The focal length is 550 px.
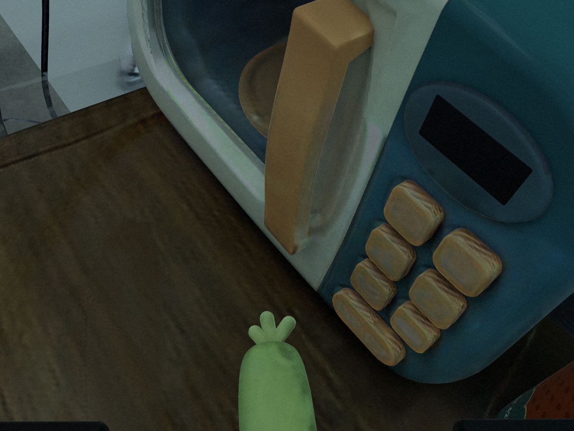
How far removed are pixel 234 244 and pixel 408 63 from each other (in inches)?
5.56

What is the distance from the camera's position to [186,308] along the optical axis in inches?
9.49

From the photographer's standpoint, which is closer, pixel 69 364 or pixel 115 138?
pixel 69 364

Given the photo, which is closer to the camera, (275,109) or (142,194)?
(275,109)

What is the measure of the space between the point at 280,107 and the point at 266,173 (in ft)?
0.111

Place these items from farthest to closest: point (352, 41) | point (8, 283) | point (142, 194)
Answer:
point (142, 194), point (8, 283), point (352, 41)

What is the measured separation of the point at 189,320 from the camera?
238 millimetres

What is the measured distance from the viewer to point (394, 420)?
8.81 inches

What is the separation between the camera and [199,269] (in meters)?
0.253

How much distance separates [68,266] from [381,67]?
16.6 cm

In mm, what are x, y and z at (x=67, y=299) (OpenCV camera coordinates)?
(-94, 36, 236)

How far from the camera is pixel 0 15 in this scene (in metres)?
1.392

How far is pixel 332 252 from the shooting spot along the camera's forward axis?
224mm

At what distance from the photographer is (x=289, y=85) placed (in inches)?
6.76

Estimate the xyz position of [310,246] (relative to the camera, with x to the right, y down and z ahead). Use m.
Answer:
(0.010, 0.013, 0.236)

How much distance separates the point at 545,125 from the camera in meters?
0.125

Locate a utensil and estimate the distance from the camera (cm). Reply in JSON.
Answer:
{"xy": [290, 400], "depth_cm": 15.2}

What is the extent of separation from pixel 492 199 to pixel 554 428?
11.0cm
